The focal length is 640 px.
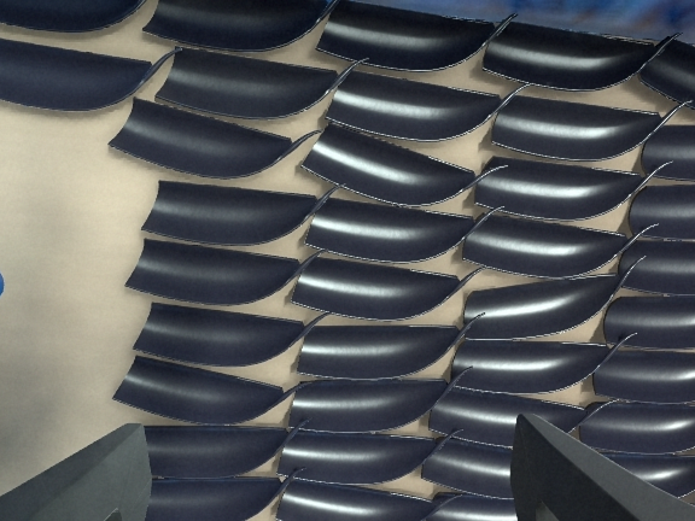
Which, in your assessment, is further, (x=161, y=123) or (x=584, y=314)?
(x=584, y=314)

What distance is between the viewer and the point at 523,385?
415mm

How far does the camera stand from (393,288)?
1.332 feet

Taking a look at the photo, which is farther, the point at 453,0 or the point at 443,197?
the point at 443,197

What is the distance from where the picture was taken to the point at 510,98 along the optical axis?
37.4cm

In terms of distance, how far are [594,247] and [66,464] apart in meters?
0.37

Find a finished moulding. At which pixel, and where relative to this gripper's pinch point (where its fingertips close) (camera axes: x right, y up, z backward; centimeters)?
(386, 404), offset (2.9, -6.1, -30.6)

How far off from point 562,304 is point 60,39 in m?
0.34

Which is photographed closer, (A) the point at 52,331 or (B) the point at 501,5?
(B) the point at 501,5

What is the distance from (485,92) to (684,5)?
0.11 m

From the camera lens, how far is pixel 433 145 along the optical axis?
15.50 inches

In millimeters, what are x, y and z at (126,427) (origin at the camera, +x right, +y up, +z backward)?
(-37, -28, -107)

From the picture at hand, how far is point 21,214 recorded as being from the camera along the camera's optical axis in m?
0.39

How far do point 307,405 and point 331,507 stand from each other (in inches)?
2.92

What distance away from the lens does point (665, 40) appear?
0.38 m

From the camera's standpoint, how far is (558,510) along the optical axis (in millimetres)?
89

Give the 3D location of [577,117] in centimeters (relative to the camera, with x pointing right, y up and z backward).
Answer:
(14.0, 8.7, -39.2)

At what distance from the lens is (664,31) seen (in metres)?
0.38
